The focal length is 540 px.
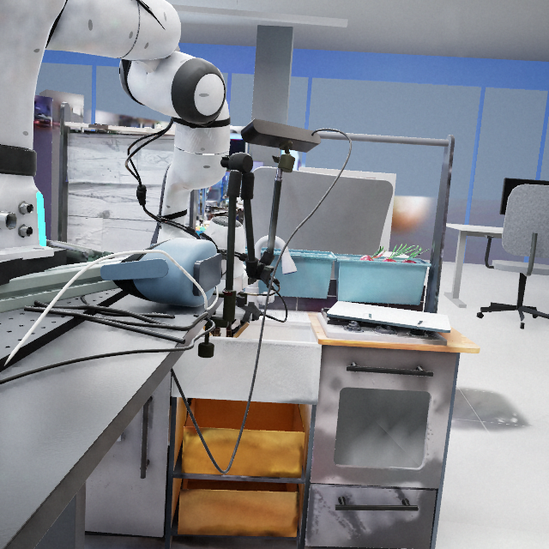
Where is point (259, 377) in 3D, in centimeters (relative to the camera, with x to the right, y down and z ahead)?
(-3.5, 24.2, 128.1)

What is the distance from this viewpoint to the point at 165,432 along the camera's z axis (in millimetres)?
1285

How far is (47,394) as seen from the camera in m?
0.458

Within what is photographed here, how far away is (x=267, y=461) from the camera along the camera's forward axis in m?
1.330

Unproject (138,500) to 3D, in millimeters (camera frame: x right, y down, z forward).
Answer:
(-329, 547, 1313)

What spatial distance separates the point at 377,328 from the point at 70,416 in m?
0.984

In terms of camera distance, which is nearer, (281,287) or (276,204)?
(276,204)

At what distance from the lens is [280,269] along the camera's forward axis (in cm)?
148.3

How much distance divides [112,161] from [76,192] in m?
0.128

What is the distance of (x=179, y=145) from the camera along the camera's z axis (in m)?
1.044

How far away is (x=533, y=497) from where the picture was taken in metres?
1.750

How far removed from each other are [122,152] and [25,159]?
737 millimetres

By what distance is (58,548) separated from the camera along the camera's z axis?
104.0cm

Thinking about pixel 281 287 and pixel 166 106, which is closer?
pixel 166 106

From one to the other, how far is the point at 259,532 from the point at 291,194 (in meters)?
1.031

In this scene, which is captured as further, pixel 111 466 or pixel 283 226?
pixel 283 226

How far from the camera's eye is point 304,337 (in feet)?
4.722
